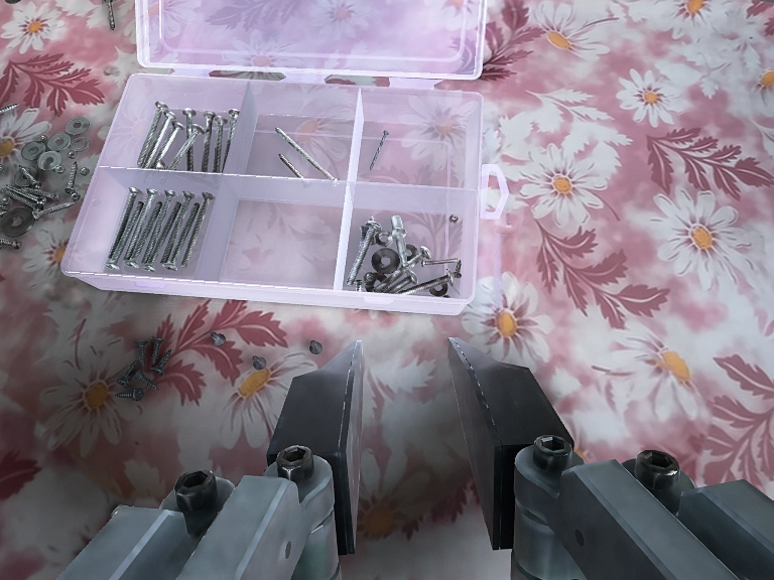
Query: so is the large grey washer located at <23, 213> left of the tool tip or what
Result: Yes
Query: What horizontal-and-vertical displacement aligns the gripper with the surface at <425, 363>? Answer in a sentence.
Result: The lateral and vertical move bringing the gripper in line with the surface at <425, 363> is 0.8 inches to the right and 3.1 inches down.
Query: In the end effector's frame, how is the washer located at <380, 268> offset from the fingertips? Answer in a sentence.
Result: It's 0.3 inches to the left, 1.1 inches down and 7.5 inches forward in the gripper's frame.
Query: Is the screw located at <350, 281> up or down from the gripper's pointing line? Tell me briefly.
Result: Move down.
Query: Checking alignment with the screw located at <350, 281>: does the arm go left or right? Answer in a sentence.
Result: From the hand's current position, the screw located at <350, 281> is to the left.
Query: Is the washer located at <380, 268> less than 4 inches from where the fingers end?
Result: No
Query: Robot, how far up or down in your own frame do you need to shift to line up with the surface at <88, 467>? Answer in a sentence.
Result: In the gripper frame, the vertical correction needed to align with the surface at <88, 467> is 5.0 inches down.
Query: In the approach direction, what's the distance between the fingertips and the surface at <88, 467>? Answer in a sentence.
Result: Moving straight along its axis, the tool tip reaches the level of the surface at <88, 467> after 4.7 inches.
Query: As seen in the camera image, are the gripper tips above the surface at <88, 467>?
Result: Yes.
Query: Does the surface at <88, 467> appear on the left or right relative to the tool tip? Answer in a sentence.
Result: To bring the tool in line with the surface at <88, 467>, nudge it left.
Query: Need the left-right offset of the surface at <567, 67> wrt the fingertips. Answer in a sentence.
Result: Laterally, the surface at <567, 67> lies away from the gripper tips by 5.6 inches to the right.
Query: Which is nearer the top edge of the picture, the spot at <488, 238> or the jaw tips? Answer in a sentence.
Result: The spot at <488, 238> is closer to the top edge than the jaw tips.
